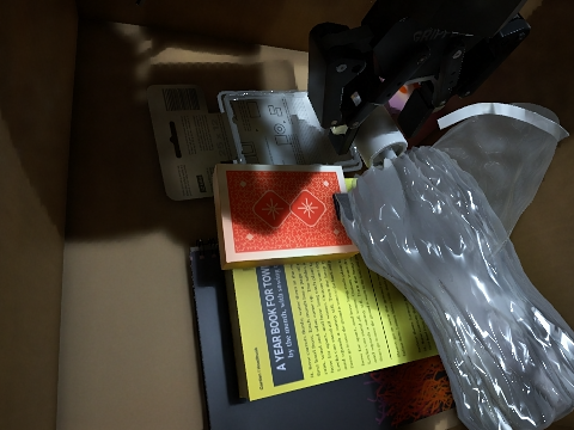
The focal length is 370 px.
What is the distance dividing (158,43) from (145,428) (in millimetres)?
306

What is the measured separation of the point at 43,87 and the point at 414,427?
337 millimetres

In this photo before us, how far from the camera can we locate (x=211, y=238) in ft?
0.932

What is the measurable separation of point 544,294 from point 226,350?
0.739ft

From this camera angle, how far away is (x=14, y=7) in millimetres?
165

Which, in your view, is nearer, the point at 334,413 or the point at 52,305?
the point at 52,305

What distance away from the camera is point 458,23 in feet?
0.564

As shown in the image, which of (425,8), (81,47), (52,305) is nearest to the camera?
(425,8)

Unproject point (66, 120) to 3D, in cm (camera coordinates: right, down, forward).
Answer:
(-15.6, -6.7, 26.7)

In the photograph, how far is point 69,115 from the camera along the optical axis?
27.9 centimetres

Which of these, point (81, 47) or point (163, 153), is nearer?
point (163, 153)

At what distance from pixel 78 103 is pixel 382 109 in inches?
9.32

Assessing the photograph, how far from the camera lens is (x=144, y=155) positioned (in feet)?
0.956

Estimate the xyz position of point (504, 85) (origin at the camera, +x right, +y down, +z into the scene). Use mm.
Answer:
(170, -101, 285)

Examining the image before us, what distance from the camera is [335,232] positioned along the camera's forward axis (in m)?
0.249

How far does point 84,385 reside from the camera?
0.226m

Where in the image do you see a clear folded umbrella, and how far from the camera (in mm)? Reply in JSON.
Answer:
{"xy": [450, 276], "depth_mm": 222}

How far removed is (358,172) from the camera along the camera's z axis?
357 mm
